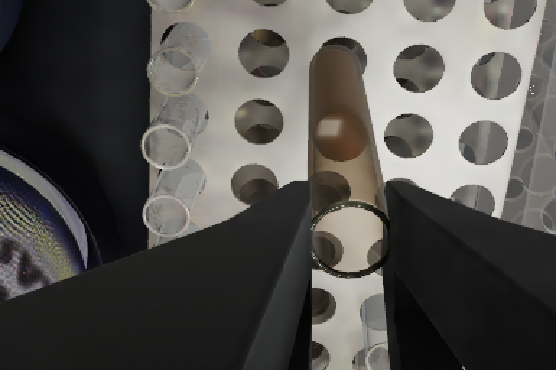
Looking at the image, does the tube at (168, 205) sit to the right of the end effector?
No
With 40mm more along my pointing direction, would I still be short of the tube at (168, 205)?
Yes
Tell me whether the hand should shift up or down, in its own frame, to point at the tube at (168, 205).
Down
